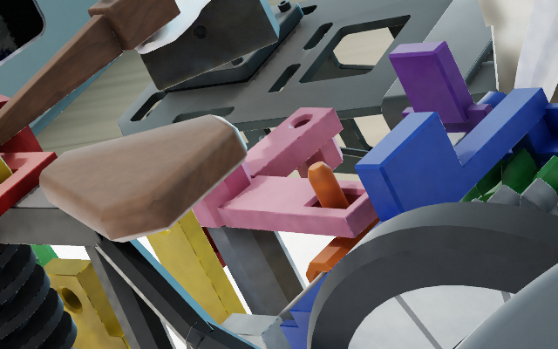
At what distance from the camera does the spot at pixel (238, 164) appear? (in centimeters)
56.1 centimeters
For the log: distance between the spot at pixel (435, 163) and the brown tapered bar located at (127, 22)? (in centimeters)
12.1 centimeters
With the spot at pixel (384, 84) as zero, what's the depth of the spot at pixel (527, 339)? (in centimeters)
-86.9 centimeters
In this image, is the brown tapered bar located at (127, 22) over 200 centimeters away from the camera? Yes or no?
no
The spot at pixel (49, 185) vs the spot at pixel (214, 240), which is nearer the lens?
the spot at pixel (49, 185)
